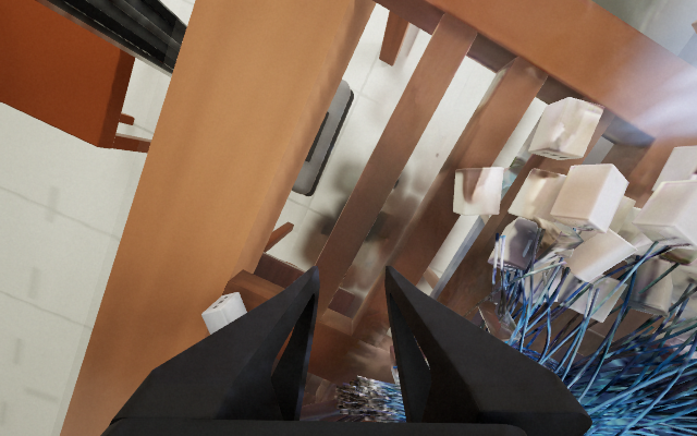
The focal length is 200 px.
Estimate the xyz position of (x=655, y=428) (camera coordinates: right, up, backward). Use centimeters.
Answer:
(22.8, -15.6, -15.1)

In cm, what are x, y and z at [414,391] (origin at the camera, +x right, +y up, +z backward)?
(2.5, -6.5, -7.7)

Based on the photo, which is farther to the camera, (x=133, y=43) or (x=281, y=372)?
(x=133, y=43)

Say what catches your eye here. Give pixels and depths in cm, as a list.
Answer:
- loose white block (468, 190): 13.9 cm

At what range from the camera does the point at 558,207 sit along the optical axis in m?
0.12

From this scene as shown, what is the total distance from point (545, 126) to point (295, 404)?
0.696 feet

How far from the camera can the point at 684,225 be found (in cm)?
11.4

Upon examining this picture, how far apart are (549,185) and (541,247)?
0.132 ft

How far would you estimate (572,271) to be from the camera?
0.14m

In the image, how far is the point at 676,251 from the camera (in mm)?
133

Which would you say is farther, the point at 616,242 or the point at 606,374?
the point at 606,374

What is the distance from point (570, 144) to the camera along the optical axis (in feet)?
0.44

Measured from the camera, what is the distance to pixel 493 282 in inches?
5.57

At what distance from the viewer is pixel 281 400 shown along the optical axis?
0.08m

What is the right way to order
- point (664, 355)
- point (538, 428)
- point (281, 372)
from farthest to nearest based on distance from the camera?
point (664, 355) → point (281, 372) → point (538, 428)

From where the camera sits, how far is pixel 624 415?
0.461ft

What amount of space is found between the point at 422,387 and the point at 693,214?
7.14 inches

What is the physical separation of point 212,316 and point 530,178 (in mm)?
243
